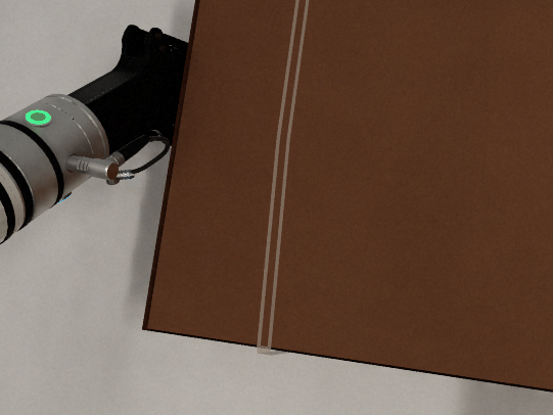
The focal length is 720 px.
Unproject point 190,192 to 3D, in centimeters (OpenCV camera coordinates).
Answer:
(-5.9, -1.1, 51.5)

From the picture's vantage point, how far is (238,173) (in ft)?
1.658

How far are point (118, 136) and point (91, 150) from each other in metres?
0.046

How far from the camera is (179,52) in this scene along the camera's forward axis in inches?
21.43

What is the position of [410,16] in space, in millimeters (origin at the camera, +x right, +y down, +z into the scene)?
(92, -131, 479)

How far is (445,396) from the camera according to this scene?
23.16 inches

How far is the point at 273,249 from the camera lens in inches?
19.34

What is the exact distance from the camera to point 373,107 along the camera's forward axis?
480mm

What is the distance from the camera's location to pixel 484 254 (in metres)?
0.447

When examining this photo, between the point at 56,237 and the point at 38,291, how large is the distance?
0.052 metres

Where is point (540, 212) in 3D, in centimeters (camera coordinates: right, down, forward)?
(16.6, 0.3, 43.9)

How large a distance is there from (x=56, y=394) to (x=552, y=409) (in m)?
0.432

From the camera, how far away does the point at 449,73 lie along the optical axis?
0.466 m

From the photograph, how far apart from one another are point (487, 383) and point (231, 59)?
32.7cm

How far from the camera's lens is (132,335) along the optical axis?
0.674m

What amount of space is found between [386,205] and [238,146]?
0.373 feet

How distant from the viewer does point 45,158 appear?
16.32 inches
